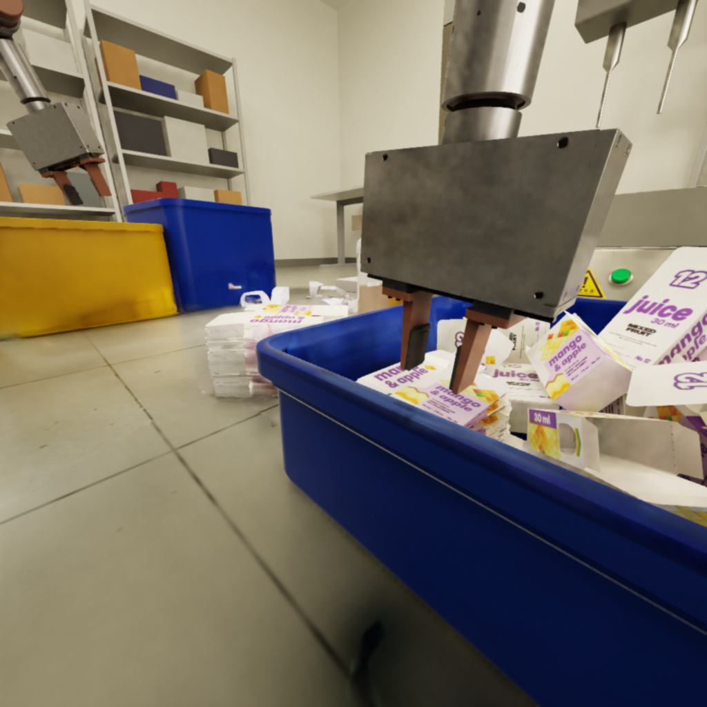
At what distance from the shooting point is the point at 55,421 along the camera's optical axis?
1.379ft

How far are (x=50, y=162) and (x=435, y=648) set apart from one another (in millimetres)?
991

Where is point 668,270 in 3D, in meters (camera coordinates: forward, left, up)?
(0.343, -0.349, 0.091)

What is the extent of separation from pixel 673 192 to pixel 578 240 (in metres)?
0.612

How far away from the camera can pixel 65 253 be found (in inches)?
33.87

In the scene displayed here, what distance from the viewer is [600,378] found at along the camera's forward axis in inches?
11.77

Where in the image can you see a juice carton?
[683, 378]

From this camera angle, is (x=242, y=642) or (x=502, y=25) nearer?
(x=502, y=25)

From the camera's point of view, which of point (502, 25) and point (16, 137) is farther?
point (16, 137)

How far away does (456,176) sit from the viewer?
178 millimetres

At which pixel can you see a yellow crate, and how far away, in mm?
(45, 262), 834 mm

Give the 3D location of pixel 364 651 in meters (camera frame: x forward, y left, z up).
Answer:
(0.177, -0.007, -0.170)

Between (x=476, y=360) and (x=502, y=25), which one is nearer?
(x=502, y=25)

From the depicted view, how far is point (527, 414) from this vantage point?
33.2cm

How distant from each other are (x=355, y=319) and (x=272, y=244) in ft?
3.737

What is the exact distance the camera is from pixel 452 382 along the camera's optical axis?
0.229 meters

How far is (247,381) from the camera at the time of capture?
0.464 metres

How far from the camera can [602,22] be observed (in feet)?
1.632

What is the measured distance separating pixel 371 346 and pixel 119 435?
0.333 metres
